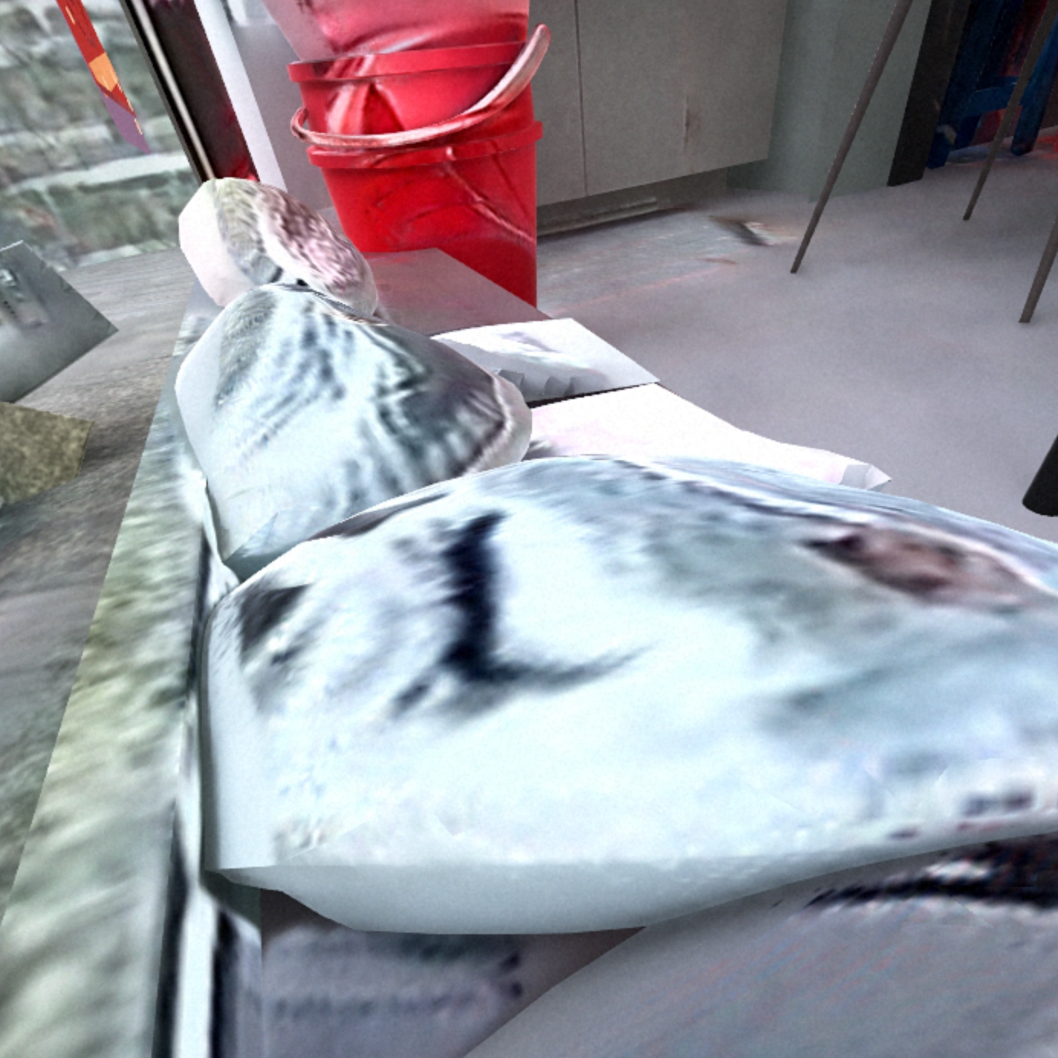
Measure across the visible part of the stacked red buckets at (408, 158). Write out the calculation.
Physical size ≈ 28.3 cm
Endpoints: (307, 153), (536, 165)
Size in the image = √((536 − 307)² + (165 − 153)²) = 229 px
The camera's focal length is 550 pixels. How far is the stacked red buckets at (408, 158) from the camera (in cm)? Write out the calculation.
Depth = focal length × physical size / size in the image = 550 × 28.3 / 229 = 68.0 cm
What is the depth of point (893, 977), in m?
0.07
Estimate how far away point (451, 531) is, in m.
0.14
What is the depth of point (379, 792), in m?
0.09
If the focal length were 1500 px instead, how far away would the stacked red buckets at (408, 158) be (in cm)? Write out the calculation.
Depth = focal length × physical size / size in the image = 1500 × 28.3 / 229 = 185.4 cm
